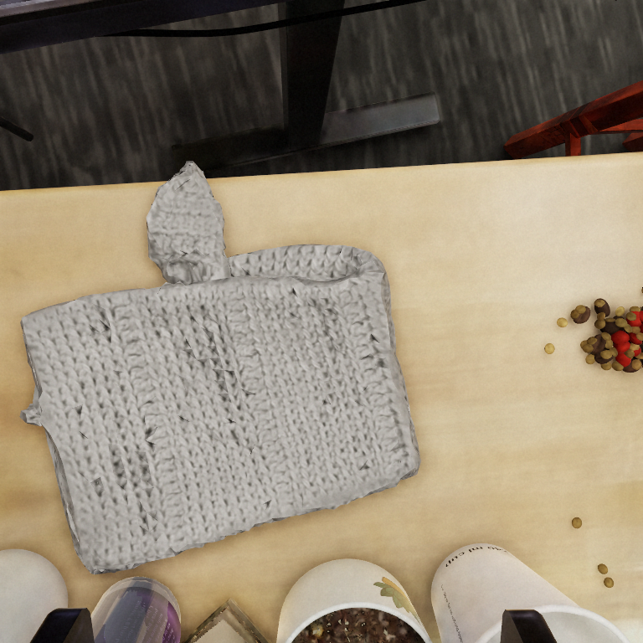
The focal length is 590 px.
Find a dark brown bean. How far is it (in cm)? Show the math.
Location: (598, 342)
Endpoints: (586, 361), (616, 349)
Span in the image = sqrt((616 - 586)**2 + (361 - 349)**2) = 32 px
Physical span ~ 1.7 cm
Distance = focal length * physical span / span in the image = 590 * 1.7 / 32 = 31.3 cm
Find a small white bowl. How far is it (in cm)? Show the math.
Location: (340, 578)
Endpoints: (284, 600), (410, 600)
Span in the image = 410 - 284 = 126 px
Physical span ~ 6.6 cm
Distance = focal length * physical span / span in the image = 590 * 6.6 / 126 = 30.9 cm
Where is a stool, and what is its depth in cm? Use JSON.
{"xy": [619, 117], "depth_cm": 91.8}
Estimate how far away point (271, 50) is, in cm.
126.6
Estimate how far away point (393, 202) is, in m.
0.319
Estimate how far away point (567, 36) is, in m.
1.287
